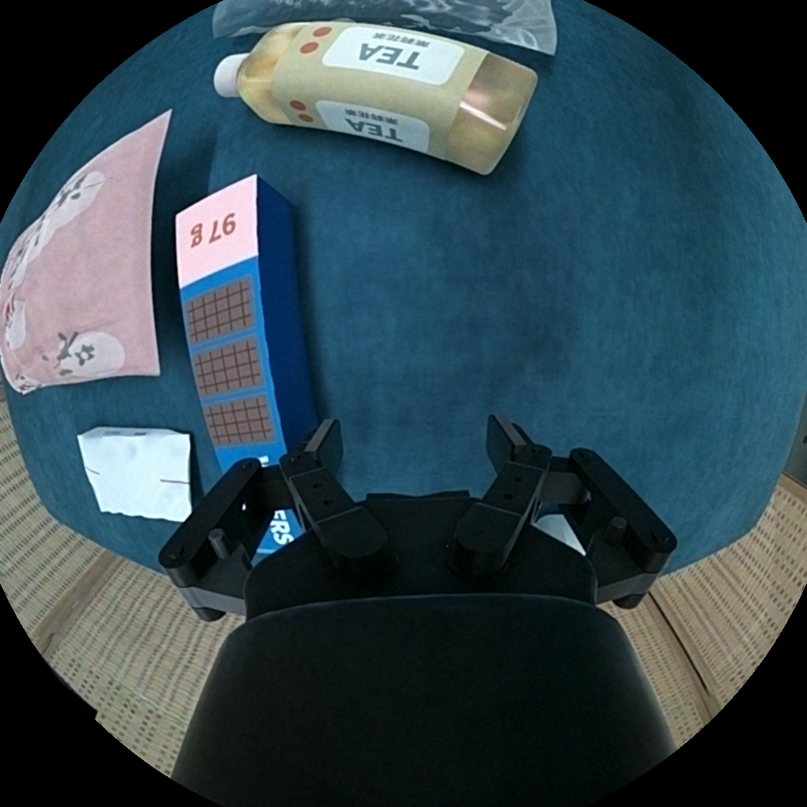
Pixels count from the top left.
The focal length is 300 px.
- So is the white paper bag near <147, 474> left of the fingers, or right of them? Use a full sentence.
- In this image, the white paper bag near <147, 474> sits on the gripper's left.
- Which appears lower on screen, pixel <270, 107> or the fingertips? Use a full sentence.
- The fingertips are lower in the image.
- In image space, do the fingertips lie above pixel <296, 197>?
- No.
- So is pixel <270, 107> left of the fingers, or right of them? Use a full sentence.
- In this image, pixel <270, 107> sits on the gripper's left.
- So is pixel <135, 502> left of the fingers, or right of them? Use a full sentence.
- In this image, pixel <135, 502> sits on the gripper's left.
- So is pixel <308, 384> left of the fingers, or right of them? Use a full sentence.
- In this image, pixel <308, 384> sits on the gripper's left.
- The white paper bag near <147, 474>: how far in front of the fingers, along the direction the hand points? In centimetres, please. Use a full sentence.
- The white paper bag near <147, 474> lies ahead of the gripper tips, along the gripper axis, by 2 centimetres.
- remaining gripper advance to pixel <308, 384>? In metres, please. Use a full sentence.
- Along the tool axis, pixel <308, 384> sits beyond the tool tip by 0.03 metres.
